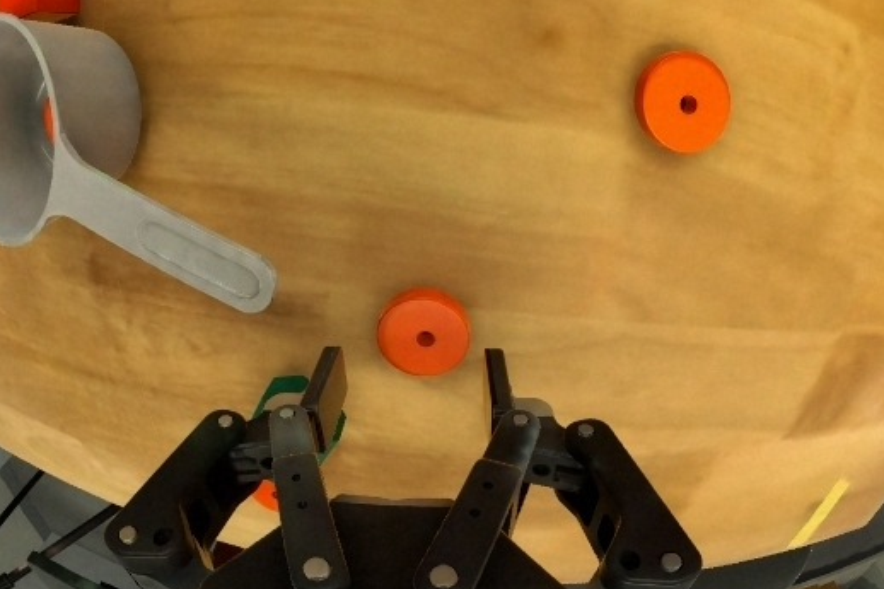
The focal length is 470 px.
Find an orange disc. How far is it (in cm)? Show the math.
Pixel: (451, 335)
Endpoints: (377, 332), (469, 332)
Size in the image = 469 − 377 = 92 px
Physical size ≈ 3.6 cm
Distance = focal length × physical size / size in the image = 470 × 3.6 / 92 = 18.4 cm
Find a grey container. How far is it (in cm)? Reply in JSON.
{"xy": [48, 183], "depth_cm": 16.1}
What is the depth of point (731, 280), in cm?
18.4
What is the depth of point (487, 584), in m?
0.079
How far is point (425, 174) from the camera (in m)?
0.172
